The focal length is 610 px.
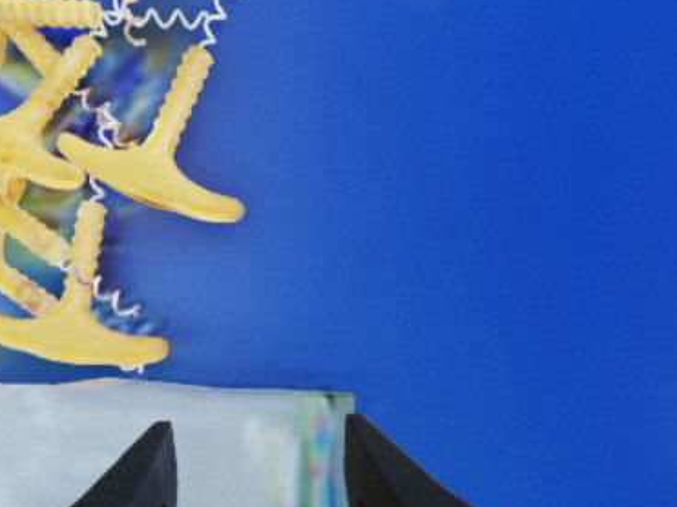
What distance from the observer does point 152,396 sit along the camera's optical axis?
223 millimetres

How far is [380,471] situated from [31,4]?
0.230 metres

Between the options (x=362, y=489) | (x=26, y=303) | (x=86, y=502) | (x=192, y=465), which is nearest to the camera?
(x=86, y=502)

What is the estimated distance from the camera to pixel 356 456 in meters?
0.099

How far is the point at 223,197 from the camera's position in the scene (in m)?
0.221

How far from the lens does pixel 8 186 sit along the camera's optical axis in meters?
0.246

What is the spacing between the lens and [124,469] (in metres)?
0.083

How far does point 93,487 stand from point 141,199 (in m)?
0.163

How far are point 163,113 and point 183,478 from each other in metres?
0.137

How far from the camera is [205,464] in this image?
0.213m

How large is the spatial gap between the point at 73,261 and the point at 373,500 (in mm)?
180

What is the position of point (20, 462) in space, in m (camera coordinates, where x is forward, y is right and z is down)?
(0.228, -0.129, 0.085)

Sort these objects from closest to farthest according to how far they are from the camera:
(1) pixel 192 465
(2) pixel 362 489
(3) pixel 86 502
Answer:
(3) pixel 86 502 < (2) pixel 362 489 < (1) pixel 192 465

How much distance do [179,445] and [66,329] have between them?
62mm

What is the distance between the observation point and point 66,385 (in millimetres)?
231

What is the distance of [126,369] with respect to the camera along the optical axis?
229mm

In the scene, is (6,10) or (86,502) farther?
(6,10)

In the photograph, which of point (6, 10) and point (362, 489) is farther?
point (6, 10)

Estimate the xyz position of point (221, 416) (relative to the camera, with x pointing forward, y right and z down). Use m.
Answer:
(0.215, -0.043, 0.060)

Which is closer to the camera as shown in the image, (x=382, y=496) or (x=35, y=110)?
(x=382, y=496)

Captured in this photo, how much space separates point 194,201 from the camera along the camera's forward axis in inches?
8.67

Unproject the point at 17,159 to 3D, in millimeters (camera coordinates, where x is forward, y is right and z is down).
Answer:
(210, -118, -35)

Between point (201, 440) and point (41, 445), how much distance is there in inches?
2.81
